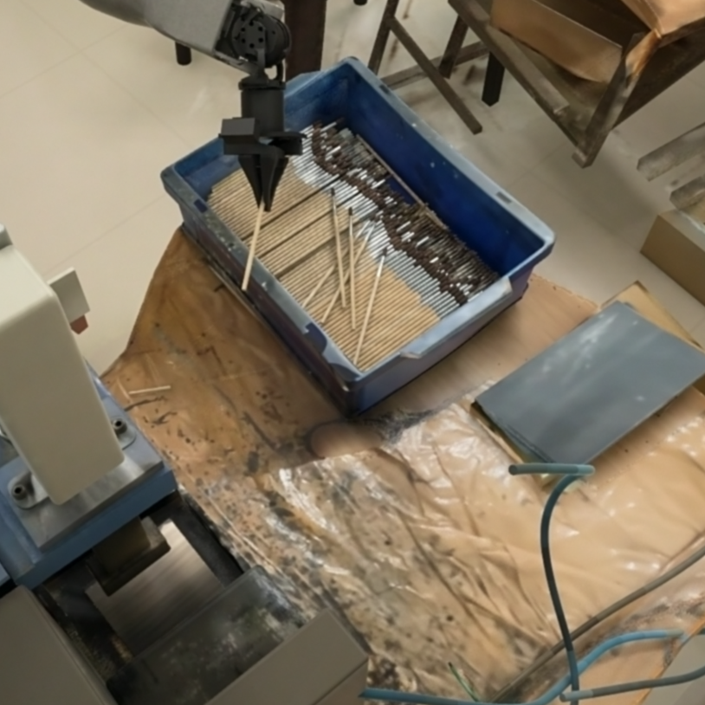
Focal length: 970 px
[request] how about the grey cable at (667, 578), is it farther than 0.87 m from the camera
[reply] Yes
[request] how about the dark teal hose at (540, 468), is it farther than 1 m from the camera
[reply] No
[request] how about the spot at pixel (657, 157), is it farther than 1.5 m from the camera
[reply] Yes
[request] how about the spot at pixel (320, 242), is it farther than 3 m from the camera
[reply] No
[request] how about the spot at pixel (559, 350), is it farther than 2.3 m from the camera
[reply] No
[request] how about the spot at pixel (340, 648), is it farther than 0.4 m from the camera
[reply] Yes
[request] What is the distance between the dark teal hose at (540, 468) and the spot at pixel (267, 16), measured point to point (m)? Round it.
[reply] Approx. 0.7 m
